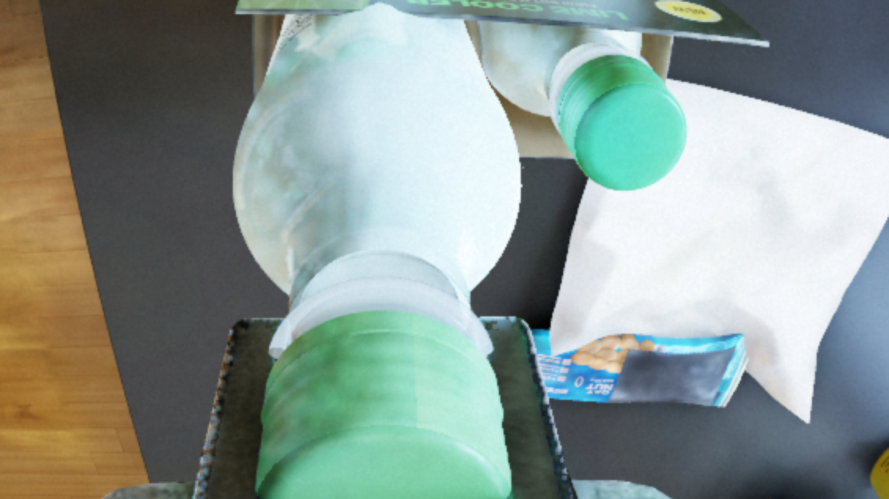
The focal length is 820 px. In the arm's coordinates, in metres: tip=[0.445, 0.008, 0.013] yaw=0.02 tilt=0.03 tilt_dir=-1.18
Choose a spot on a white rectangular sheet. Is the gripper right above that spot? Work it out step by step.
White rectangular sheet: at (669, 260)
Where the gripper would land: (379, 359)
Offset right in the image: about 0.143 m
Offset up in the image: about -0.133 m, after correcting for the viewing angle (in raw pixels, the point is above the landing spot)
Image right, in the arm's axes = (cos(yaw), sin(yaw)) = (cos(0.02), sin(0.02)) = (1.000, 0.020)
Image up, in the arm's axes = (-sin(yaw), cos(yaw)) = (-0.020, 1.000)
Move = offset right * image right + offset up * image up = 0.143 * (1.000, 0.020) + (-0.133) * (-0.020, 1.000) = (0.146, -0.130) m
Target = tip + move = (0.445, 0.008) + (0.146, -0.130) = (0.591, -0.122) m
Length of the move = sqrt(0.146^2 + (-0.130)^2) = 0.195 m
Lined up (within 0.02 m)? 0.195 >= 0.02, so no
